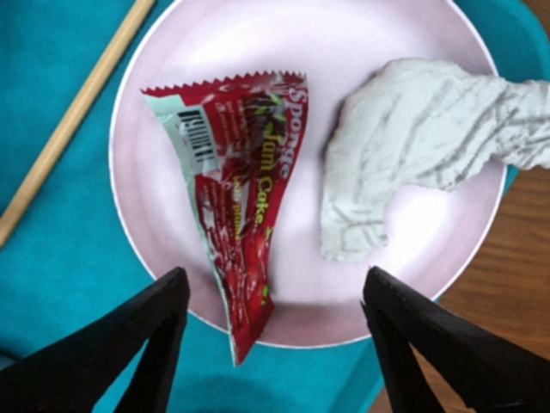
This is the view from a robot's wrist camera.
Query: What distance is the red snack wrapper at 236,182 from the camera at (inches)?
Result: 4.9 inches
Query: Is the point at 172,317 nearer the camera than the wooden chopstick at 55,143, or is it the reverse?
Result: The point at 172,317
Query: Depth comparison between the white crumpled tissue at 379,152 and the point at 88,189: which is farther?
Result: The point at 88,189
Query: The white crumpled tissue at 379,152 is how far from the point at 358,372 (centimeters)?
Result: 14.7 centimeters
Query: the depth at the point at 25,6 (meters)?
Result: 0.128 meters
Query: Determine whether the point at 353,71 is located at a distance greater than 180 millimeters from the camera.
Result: No
